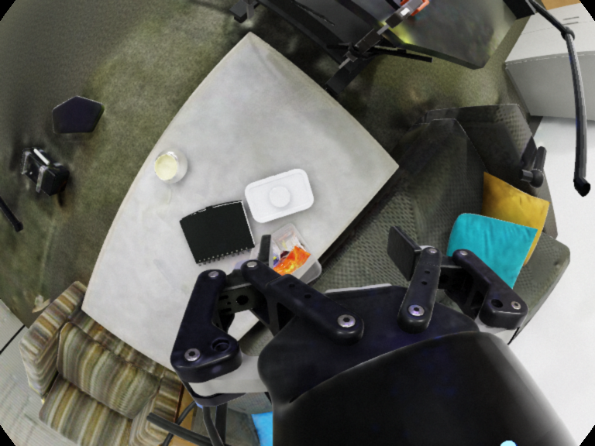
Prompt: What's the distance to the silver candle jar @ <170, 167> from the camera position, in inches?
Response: 21.0 inches

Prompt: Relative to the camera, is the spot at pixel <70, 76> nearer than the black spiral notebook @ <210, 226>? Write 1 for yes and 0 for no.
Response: 0

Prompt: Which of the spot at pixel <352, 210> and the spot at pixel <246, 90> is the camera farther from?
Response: the spot at pixel <352, 210>

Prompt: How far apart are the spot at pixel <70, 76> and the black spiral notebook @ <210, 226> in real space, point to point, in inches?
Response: 48.1 inches

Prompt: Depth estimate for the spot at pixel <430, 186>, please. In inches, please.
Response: 27.9 inches

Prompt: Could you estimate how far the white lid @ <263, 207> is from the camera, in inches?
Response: 24.0 inches

